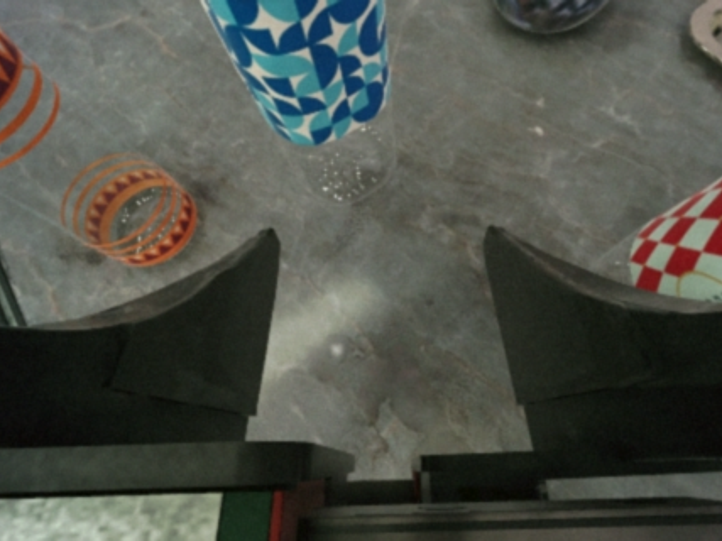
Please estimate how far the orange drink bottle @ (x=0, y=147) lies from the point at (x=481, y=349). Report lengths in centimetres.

23.7

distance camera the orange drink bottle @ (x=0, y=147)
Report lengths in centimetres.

15.7

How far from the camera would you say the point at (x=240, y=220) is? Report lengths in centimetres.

26.4

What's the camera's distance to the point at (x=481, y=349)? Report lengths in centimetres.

21.1

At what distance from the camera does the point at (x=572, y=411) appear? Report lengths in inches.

3.4

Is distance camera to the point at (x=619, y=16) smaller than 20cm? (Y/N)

N

